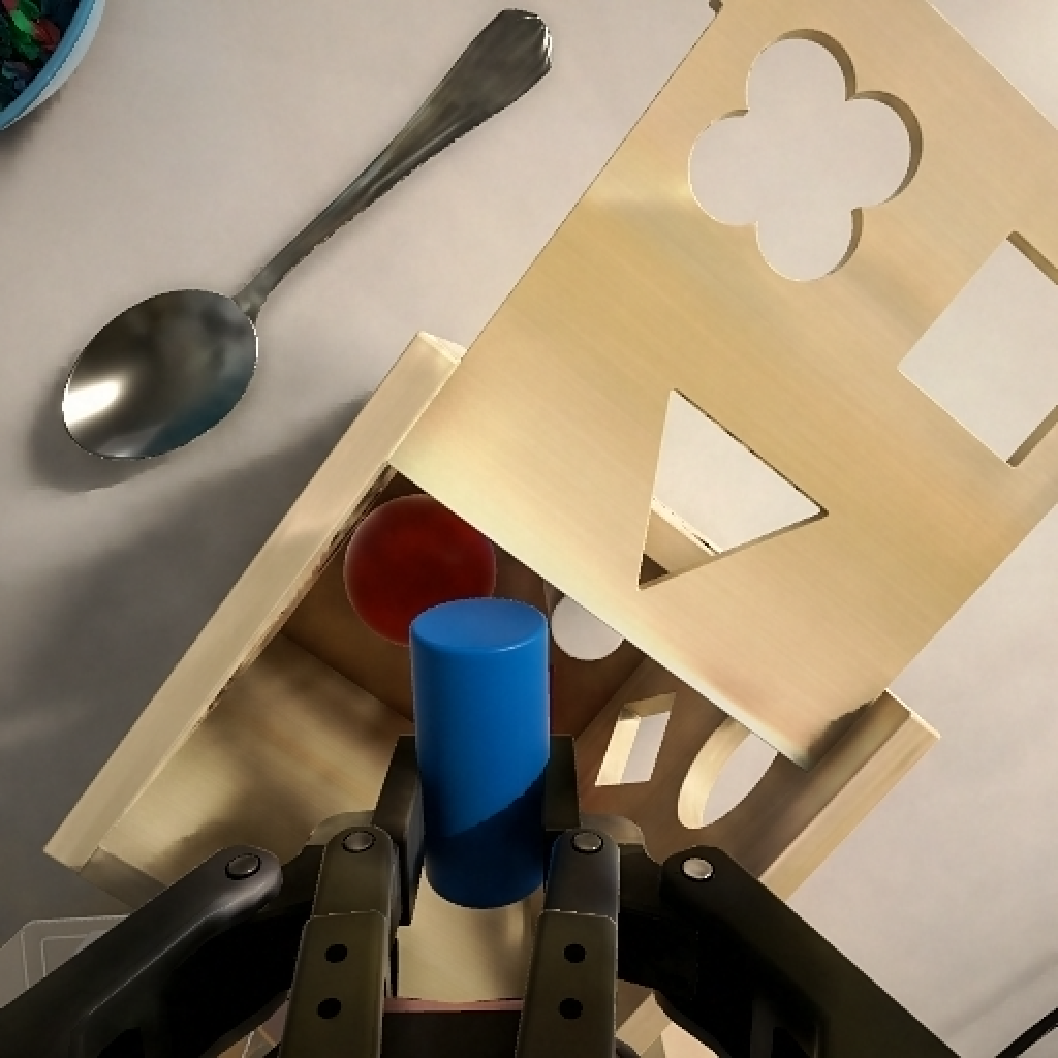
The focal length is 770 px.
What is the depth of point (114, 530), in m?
0.296
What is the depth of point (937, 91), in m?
0.151
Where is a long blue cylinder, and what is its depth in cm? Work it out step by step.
Location: (496, 755)
Endpoints: (477, 599), (486, 908)
Size in the image = √((486 − 477)² + (908 − 599)²) = 309 px
Actual size ≈ 6.5 cm
Distance from the camera = focal length × actual size / size in the image = 770 × 6.5 / 309 = 16.2 cm
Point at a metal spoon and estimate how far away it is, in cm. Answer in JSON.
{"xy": [127, 381], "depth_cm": 27.2}
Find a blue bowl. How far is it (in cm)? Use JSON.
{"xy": [77, 29], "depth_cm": 20.2}
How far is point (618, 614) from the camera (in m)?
0.172
